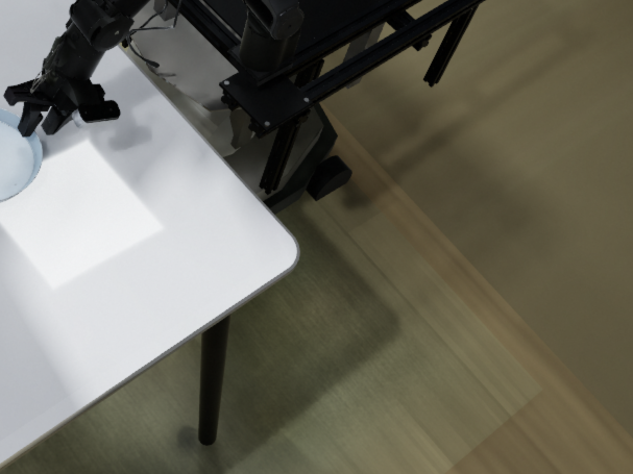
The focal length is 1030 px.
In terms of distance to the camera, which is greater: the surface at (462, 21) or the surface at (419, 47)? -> the surface at (462, 21)
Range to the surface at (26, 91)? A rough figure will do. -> approximately 5 feet
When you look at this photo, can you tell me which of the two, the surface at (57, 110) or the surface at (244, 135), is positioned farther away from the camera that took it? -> the surface at (244, 135)
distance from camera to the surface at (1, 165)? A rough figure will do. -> approximately 5 feet
